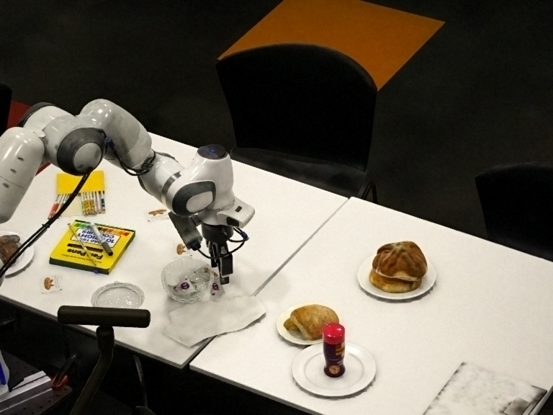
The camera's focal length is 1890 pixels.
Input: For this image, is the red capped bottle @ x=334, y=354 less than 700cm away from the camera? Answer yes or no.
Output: Yes
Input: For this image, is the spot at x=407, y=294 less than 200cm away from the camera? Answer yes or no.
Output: No
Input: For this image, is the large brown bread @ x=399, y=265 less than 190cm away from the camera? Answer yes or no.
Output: No
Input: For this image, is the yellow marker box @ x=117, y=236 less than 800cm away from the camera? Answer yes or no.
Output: Yes
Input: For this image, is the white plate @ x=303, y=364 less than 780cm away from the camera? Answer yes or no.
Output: Yes
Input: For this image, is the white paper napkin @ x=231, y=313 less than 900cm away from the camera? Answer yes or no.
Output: Yes
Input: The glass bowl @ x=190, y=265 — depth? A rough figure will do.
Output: Close to 452cm.
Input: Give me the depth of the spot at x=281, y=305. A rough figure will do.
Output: Roughly 445cm.
